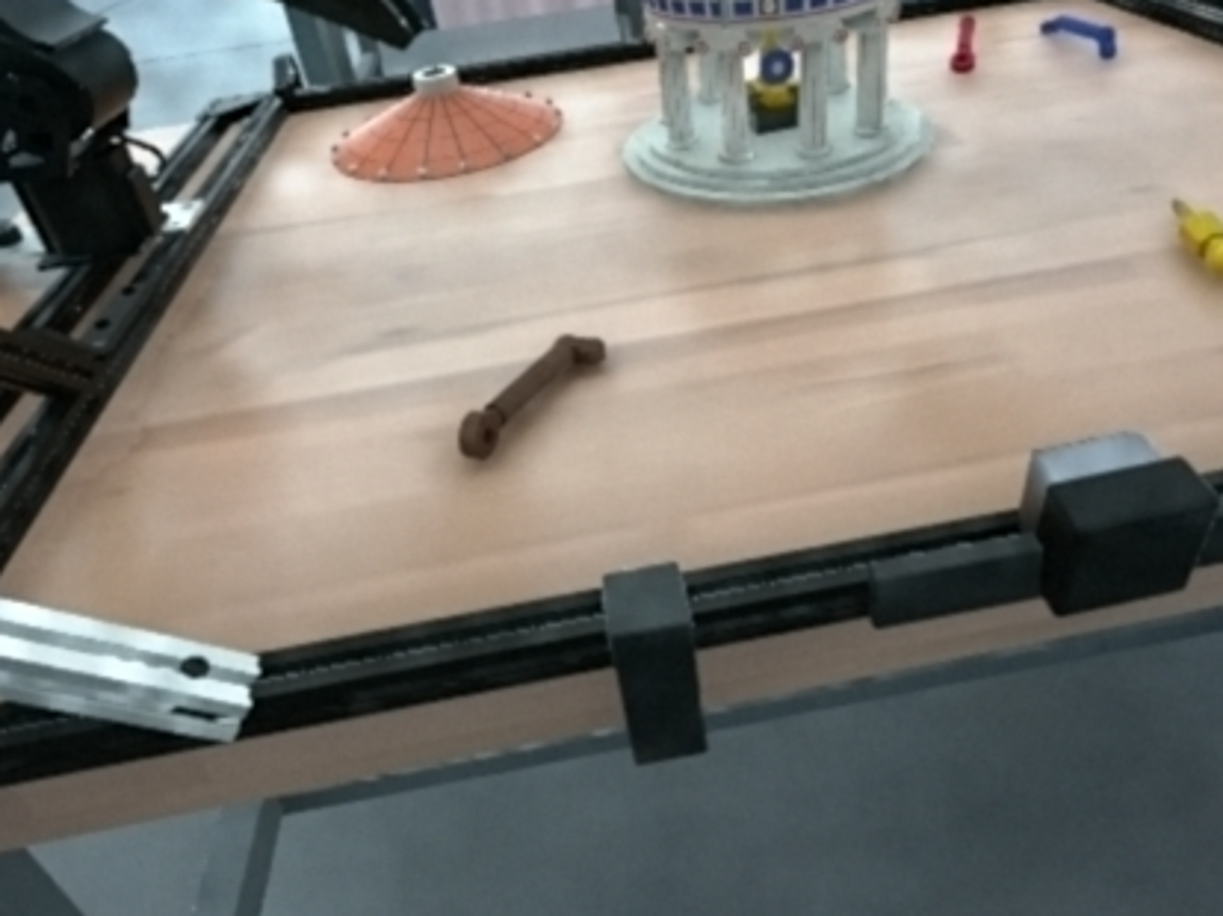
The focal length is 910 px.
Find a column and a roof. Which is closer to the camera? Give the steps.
Column: at (807, 84), depth ≈ 60.0 cm
Roof: at (500, 134), depth ≈ 75.8 cm
Comparison: 60.0 < 75.8
Answer: column
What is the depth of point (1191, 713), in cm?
115.1
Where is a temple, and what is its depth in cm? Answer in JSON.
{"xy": [689, 163], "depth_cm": 64.3}
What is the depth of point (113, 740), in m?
0.303
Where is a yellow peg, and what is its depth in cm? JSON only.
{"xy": [1206, 226], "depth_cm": 48.5}
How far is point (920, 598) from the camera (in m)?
0.308
